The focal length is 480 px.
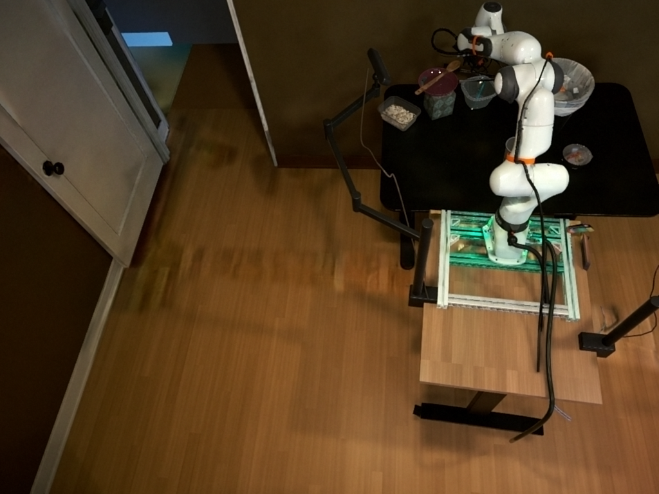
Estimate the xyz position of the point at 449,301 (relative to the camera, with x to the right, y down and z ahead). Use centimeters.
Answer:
(45.2, 20.5, 182.5)

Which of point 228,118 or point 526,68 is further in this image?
point 228,118

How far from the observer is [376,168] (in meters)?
3.168

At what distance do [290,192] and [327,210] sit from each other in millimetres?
292

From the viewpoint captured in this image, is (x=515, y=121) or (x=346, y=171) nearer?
(x=346, y=171)

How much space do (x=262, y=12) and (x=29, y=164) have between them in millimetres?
1253

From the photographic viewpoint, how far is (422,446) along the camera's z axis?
2311mm

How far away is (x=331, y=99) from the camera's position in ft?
8.921

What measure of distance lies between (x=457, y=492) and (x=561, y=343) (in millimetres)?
927

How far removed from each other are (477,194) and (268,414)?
4.857 feet

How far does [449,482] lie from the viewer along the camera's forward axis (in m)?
2.225

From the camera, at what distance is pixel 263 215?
10.070 feet

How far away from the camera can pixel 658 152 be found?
284.3 cm

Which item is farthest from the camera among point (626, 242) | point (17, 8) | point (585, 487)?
point (626, 242)

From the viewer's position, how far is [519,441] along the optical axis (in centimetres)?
228.5

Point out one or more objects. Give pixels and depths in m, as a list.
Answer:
- patterned tissue box (443,105): 2.347 m

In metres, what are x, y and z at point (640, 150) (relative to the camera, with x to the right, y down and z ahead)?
(1.416, -0.442, 2.210)

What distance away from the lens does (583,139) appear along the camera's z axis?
2270 millimetres
